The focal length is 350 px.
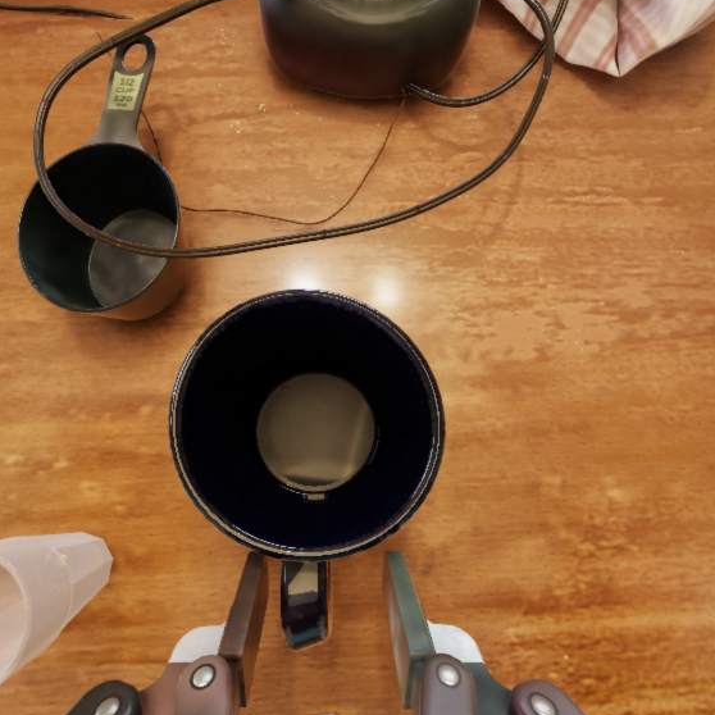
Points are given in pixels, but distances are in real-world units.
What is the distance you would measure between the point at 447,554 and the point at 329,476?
76mm

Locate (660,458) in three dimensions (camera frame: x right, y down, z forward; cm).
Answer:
(16.8, 5.9, 20.8)

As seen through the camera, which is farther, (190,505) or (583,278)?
(583,278)

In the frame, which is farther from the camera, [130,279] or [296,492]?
[130,279]

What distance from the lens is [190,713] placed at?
63 mm

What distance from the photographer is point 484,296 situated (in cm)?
22.4

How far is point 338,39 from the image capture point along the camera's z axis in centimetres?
21.5

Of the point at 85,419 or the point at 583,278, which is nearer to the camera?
the point at 85,419

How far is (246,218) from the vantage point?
0.22m

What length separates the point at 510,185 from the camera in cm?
24.6

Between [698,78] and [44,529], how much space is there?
0.50m

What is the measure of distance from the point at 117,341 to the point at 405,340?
179 millimetres

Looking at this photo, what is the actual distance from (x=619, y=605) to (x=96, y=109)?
0.43 m

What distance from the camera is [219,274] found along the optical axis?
0.21m

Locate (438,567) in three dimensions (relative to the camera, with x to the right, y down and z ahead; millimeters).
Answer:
(42, 113, 180)

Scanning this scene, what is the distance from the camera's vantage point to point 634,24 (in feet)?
0.81

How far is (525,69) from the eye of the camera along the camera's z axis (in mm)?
224
